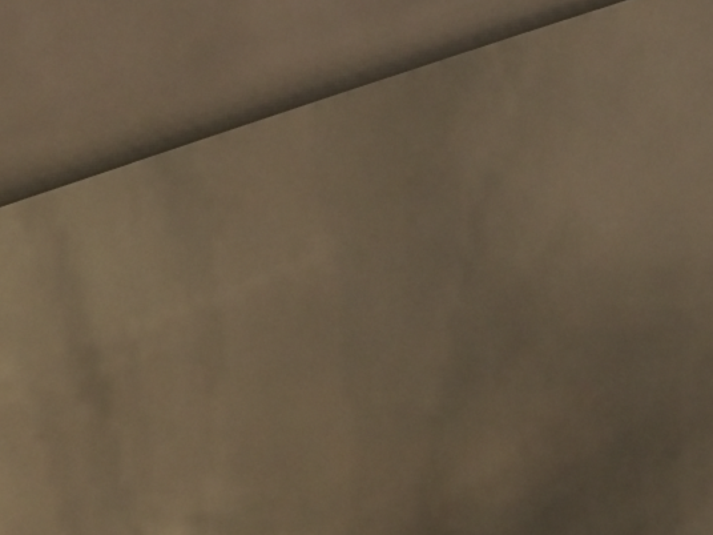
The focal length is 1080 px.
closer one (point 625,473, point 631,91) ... Point 631,91
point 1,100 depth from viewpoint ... 12 cm
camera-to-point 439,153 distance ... 12 cm
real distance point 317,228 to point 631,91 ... 4 cm
